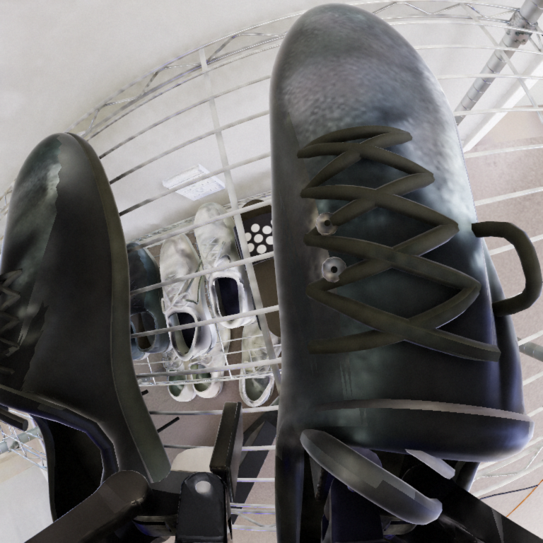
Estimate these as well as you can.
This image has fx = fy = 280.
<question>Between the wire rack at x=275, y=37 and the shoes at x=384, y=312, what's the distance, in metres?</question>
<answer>About 0.243 m apart.</answer>
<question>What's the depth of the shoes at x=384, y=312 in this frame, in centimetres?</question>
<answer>Its depth is about 5.1 cm.</answer>
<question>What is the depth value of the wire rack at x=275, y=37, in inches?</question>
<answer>Close to 6.9 in.</answer>
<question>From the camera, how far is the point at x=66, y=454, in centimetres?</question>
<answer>The camera is 14.6 cm from the point at x=66, y=454.</answer>
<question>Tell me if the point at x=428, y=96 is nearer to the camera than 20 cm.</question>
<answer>yes</answer>
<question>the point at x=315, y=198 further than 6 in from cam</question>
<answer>no</answer>
